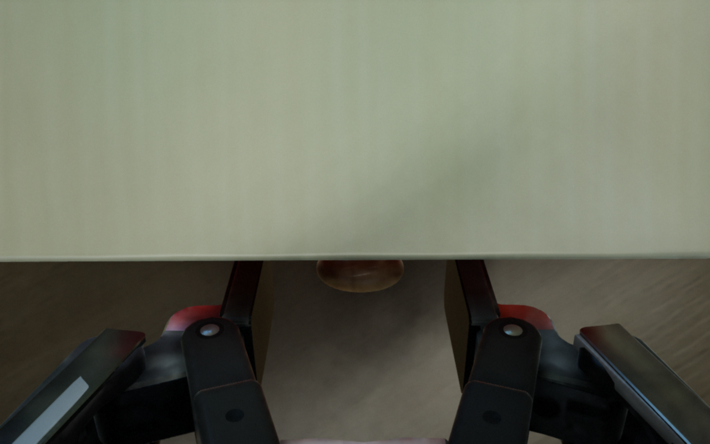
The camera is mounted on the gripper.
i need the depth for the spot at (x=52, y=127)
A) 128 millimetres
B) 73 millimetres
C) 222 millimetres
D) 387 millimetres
A

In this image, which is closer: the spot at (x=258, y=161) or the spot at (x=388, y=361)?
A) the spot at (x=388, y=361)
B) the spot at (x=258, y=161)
B

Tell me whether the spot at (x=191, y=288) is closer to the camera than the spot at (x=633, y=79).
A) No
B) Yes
A

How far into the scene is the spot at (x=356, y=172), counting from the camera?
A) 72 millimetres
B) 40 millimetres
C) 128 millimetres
C

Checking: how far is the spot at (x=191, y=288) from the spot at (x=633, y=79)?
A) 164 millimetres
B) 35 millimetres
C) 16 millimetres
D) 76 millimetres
A

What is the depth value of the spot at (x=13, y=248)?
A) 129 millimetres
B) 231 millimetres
A

